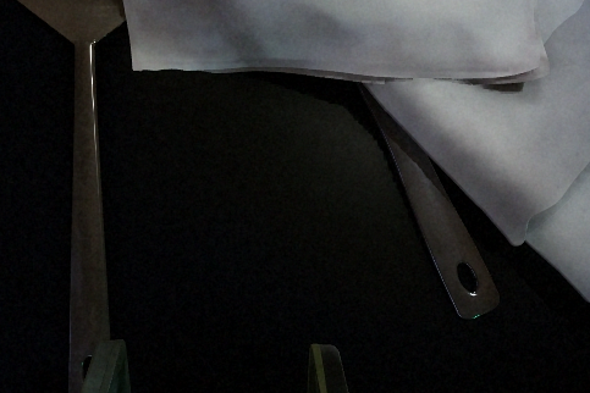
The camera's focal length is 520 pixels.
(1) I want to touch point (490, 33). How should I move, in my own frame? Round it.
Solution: right 10 centimeters, then up 7 centimeters, then forward 10 centimeters
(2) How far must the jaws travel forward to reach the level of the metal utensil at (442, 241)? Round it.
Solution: 9 centimeters
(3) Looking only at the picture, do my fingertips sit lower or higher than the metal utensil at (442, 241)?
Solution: lower
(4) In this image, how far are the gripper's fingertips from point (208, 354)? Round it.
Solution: 10 centimeters
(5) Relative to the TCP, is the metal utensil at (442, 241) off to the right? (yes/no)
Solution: yes
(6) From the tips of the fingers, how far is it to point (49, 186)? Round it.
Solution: 13 centimeters
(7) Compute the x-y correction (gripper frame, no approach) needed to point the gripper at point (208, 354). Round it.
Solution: left 1 centimeter, then down 6 centimeters
